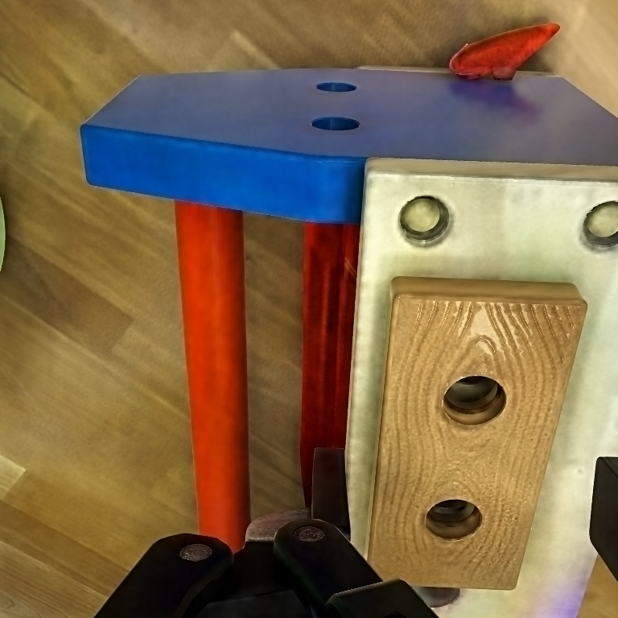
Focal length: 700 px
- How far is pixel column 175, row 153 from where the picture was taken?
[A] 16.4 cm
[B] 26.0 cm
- A
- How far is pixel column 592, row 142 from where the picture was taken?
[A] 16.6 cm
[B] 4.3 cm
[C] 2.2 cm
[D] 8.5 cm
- A
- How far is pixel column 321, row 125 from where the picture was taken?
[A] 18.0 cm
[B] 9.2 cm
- A
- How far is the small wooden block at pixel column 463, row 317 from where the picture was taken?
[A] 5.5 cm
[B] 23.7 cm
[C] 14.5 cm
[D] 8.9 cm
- C
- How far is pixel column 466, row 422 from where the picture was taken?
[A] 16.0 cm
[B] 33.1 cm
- A
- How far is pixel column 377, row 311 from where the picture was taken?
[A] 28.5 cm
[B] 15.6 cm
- B
